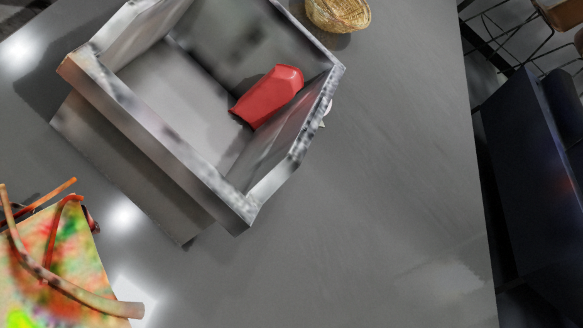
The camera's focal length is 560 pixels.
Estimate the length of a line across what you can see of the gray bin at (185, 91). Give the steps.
Actual size ≈ 27.2 cm
Opposite edges: (114, 14), (285, 180)
Apparent size = √((285 − 114)² + (180 − 14)²) = 238 px
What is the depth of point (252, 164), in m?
0.738
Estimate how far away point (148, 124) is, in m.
0.607
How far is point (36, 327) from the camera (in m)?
0.459
